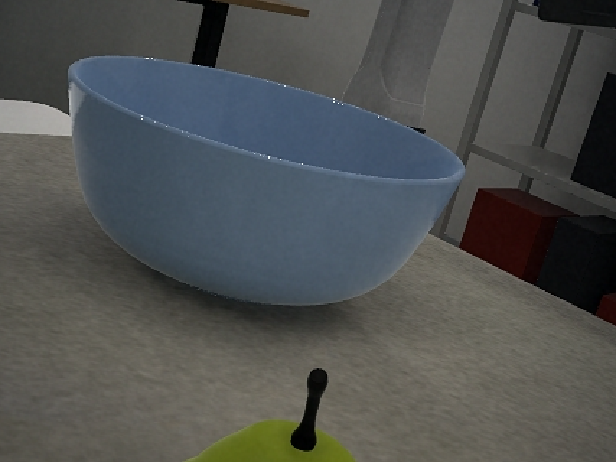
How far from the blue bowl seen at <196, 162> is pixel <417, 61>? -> 0.542 m
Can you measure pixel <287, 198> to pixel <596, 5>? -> 0.154 m
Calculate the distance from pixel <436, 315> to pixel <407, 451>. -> 0.164 m
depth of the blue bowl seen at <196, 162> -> 0.410 m
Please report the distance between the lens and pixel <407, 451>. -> 0.381 m
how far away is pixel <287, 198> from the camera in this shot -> 0.413 m
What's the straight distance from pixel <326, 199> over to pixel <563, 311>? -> 0.247 m
